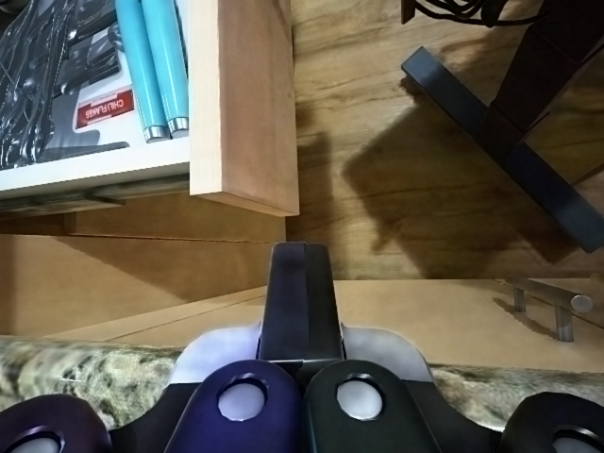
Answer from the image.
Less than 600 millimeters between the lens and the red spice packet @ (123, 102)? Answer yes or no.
Yes.
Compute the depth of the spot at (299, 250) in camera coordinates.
I'd estimate 71 millimeters.
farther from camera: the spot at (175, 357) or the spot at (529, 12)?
I'd go with the spot at (529, 12).
